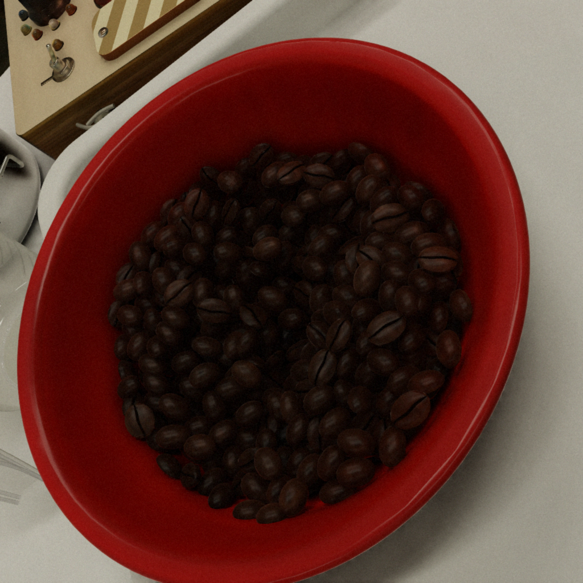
the spot at (334, 275) depth (from camera) ... 21.1 cm
range the spot at (155, 295) to the spot at (431, 579) ... 12.9 cm
distance between the spot at (395, 575) and the spot at (487, 499) ... 3.5 cm
the spot at (155, 295) depth estimate ... 23.2 cm
distance between the spot at (144, 185) and the spot at (44, 290) ... 5.1 cm
